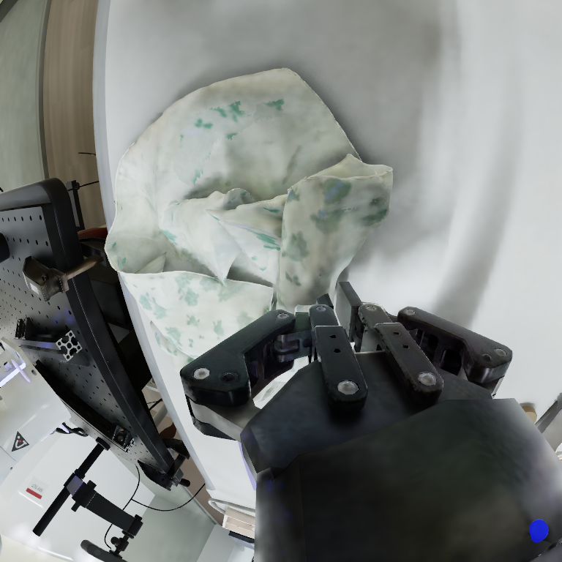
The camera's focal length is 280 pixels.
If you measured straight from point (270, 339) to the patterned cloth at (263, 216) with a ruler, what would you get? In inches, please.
2.9 in
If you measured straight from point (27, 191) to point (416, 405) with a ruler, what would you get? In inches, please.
16.0 in
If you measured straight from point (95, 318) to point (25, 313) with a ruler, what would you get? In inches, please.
8.8 in
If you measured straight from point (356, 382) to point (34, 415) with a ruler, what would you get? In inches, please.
19.1 in
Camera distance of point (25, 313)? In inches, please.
13.7 in
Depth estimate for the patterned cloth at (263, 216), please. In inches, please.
6.1 in
